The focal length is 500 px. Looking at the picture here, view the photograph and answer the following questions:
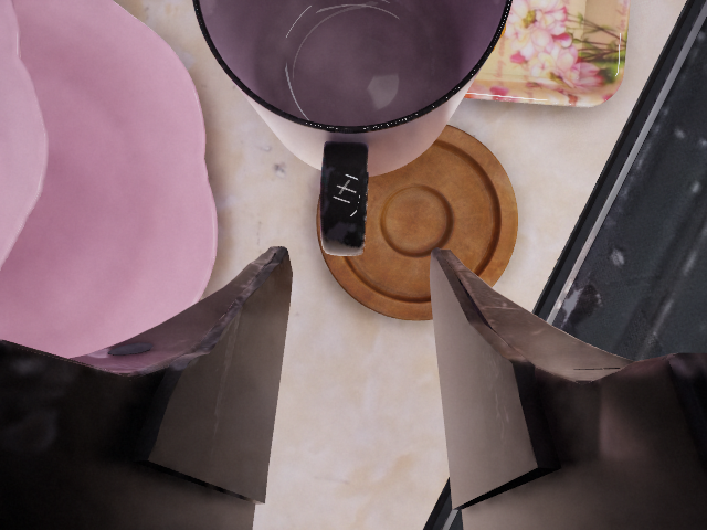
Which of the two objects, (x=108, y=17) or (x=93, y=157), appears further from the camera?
(x=93, y=157)

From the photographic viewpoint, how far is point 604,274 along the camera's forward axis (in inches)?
11.17

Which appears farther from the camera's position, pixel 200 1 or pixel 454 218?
pixel 454 218

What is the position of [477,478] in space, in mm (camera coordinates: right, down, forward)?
(22, 38, 89)

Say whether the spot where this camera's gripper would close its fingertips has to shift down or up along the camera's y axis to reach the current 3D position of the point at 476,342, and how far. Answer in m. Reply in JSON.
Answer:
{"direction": "down", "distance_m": 0.019}

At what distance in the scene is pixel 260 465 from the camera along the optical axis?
116 mm

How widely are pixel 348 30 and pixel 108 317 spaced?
0.20 m

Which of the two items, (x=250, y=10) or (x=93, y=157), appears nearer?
(x=250, y=10)

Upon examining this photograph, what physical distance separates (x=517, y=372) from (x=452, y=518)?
0.26 metres

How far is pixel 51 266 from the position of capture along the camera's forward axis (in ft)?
0.95

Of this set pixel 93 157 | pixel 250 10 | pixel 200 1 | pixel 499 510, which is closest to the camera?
pixel 499 510

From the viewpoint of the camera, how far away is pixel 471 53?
0.18 meters

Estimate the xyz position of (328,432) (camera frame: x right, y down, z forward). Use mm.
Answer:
(-14, 97, 288)

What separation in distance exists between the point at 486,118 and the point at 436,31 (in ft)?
0.28

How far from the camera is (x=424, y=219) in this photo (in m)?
0.28

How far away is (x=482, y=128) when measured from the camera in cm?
28.4

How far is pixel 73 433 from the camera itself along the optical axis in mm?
47

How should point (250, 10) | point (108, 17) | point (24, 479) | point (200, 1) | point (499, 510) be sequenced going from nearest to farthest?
point (24, 479)
point (499, 510)
point (200, 1)
point (250, 10)
point (108, 17)

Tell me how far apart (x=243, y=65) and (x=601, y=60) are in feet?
0.66

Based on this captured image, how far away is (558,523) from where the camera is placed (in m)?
0.06

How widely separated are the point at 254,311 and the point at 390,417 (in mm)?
200

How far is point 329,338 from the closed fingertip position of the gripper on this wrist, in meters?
0.15

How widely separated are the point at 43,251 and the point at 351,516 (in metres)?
0.24

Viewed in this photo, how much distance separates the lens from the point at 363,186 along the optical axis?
0.14 m

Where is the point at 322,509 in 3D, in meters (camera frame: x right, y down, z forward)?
(-0.018, 0.142, 0.288)

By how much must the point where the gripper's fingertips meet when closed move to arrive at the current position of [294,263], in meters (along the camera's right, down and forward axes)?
(-0.036, 0.005, 0.145)

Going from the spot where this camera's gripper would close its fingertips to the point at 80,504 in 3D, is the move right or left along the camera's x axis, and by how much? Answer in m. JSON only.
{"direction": "left", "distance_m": 0.028}
